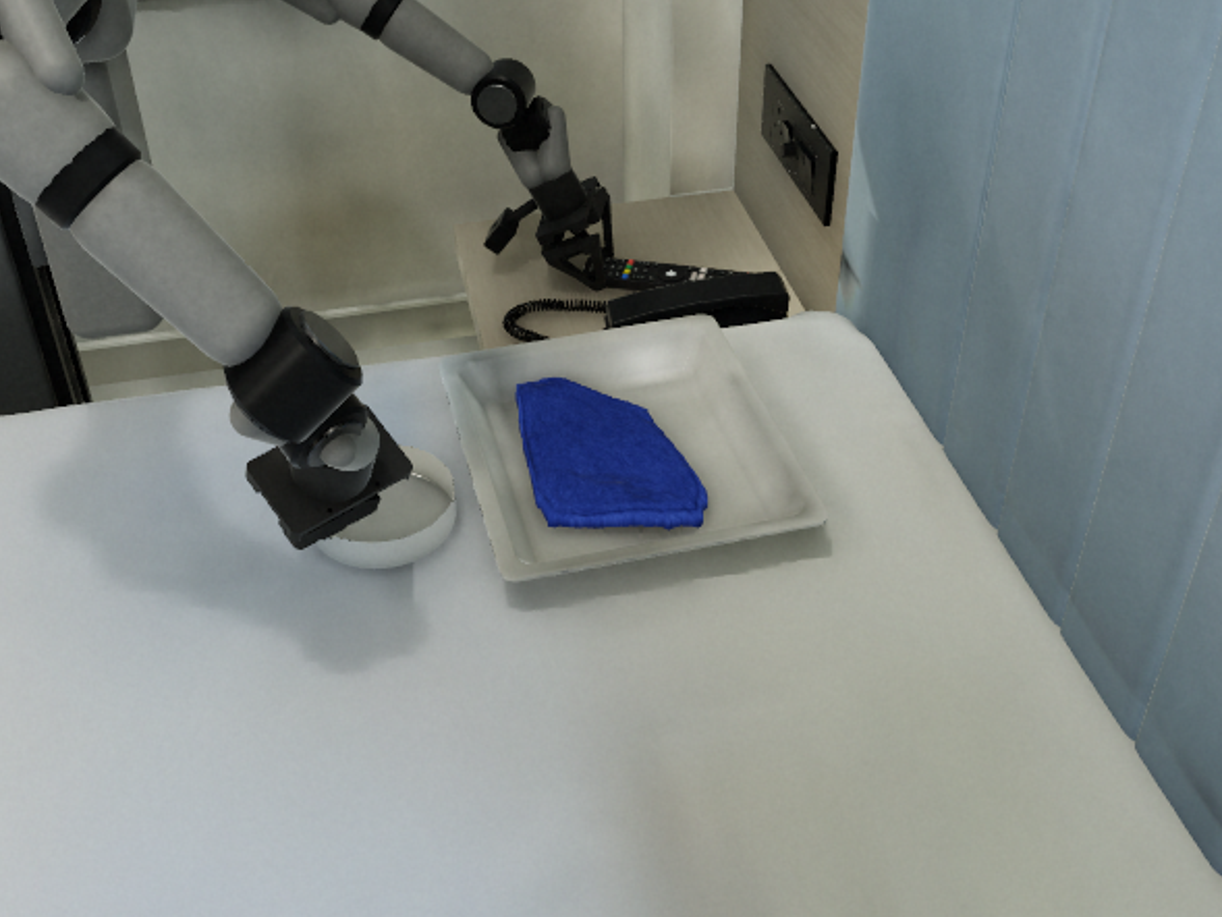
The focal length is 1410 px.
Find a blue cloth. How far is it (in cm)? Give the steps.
Position in the image: (596, 438)
Opposite edges: (523, 452), (682, 455)
Apparent size = sqrt((682 - 523)**2 + (455 - 452)**2) = 159 px
Real size ~ 12.5 cm
Depth = focal length * real size / apparent size = 1410 * 12.5 / 159 = 110.8 cm
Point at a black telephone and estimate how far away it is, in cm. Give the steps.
Position in the image: (667, 306)
Opposite edges: (605, 308), (788, 290)
Apparent size = sqrt((788 - 605)**2 + (308 - 290)**2) = 184 px
Real size ~ 19.9 cm
Depth = focal length * real size / apparent size = 1410 * 19.9 / 184 = 152.5 cm
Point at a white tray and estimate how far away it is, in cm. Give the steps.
Position in the image: (687, 378)
Opposite edges: (469, 471), (771, 415)
Apparent size = sqrt((771 - 469)**2 + (471 - 415)**2) = 307 px
Real size ~ 24.4 cm
Depth = focal length * real size / apparent size = 1410 * 24.4 / 307 = 112.1 cm
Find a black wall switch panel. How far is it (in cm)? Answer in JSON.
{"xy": [779, 92], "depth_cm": 158.6}
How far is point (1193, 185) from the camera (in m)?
0.744
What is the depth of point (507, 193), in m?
2.133
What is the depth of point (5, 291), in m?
1.330
